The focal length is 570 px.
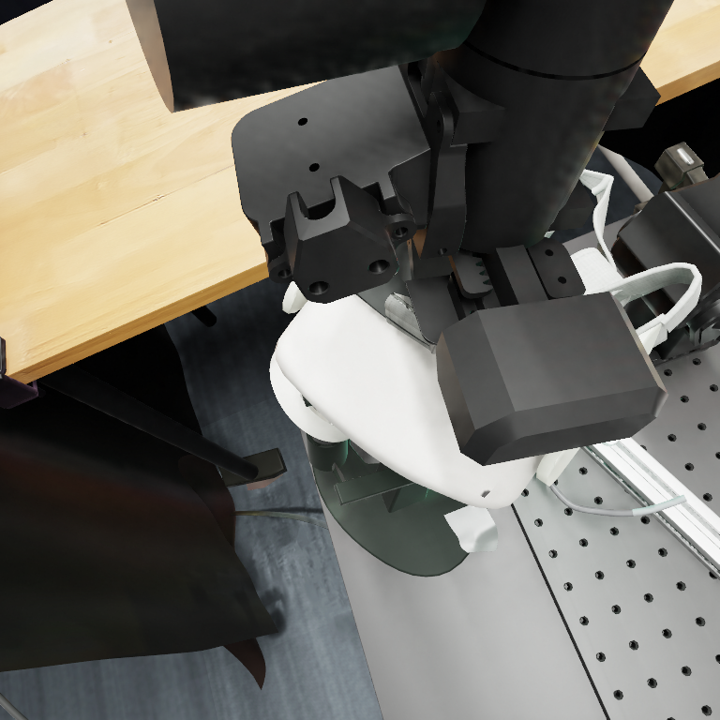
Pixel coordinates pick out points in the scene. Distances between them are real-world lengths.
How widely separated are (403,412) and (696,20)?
608mm

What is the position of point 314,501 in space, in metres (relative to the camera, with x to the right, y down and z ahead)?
(-0.109, 0.339, 1.374)

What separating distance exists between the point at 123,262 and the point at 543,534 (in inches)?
20.30

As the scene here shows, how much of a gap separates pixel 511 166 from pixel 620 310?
2.21 inches

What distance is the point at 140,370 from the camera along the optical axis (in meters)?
1.30

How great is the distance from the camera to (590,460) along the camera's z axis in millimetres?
472

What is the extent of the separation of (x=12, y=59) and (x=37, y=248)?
35.3 cm

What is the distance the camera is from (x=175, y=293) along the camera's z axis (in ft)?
2.01

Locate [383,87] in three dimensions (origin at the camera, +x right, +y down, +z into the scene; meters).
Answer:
(0.007, -0.082, 0.173)

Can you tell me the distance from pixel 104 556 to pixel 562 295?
2.757 ft

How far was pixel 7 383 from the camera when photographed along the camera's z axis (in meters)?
0.62

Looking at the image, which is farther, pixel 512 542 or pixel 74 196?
pixel 74 196

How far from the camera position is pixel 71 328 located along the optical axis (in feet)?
2.04

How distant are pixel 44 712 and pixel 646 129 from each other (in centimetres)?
195.9

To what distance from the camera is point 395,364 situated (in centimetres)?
29.4

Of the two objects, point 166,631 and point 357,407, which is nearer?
point 357,407

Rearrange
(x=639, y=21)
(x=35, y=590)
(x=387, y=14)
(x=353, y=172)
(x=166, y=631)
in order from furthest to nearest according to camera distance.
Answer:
1. (x=166, y=631)
2. (x=35, y=590)
3. (x=353, y=172)
4. (x=639, y=21)
5. (x=387, y=14)

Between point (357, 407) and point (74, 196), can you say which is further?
point (74, 196)

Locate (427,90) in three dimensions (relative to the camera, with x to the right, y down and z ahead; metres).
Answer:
(0.019, -0.077, 0.163)

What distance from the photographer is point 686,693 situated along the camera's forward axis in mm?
403

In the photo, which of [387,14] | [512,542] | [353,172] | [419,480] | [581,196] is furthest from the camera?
[512,542]

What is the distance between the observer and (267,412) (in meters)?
1.48

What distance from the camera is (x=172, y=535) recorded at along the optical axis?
43.33 inches
